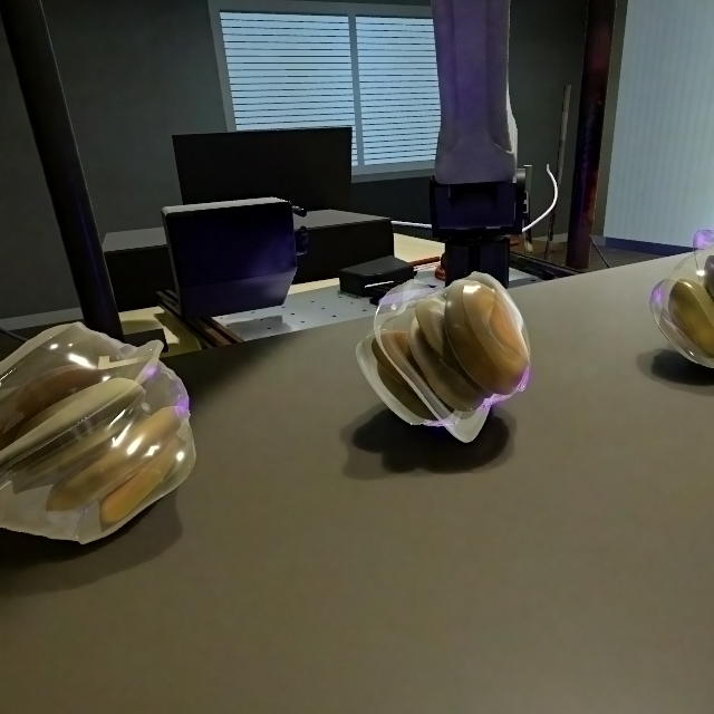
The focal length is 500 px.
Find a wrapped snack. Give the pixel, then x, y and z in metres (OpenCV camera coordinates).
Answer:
(117,446), at (-0.041, 0.015, 0.086)

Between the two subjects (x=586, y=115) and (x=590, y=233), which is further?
(x=590, y=233)

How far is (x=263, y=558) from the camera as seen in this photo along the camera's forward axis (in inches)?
3.40

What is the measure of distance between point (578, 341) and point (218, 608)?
14.1cm

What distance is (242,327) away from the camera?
578mm

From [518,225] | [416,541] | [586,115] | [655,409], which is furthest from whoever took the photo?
[586,115]

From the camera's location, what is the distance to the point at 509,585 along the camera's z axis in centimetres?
7.7

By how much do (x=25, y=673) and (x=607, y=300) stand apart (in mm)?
219

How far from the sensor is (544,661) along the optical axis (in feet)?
0.215

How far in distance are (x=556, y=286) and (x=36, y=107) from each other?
1.606 feet

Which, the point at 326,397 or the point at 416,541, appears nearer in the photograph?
the point at 416,541

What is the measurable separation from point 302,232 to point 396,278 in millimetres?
194

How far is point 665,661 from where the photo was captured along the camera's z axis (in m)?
0.064

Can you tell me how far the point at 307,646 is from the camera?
0.229 feet

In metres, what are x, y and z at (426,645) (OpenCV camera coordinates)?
(0.010, 0.040, 0.069)

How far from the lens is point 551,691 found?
0.203 feet

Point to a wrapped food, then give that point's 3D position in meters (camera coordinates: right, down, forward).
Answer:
[427, 364], at (0.015, 0.002, 0.104)

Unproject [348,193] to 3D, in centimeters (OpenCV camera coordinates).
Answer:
(-1.9, -36.4, 111.5)

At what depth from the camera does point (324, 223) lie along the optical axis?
0.842 m
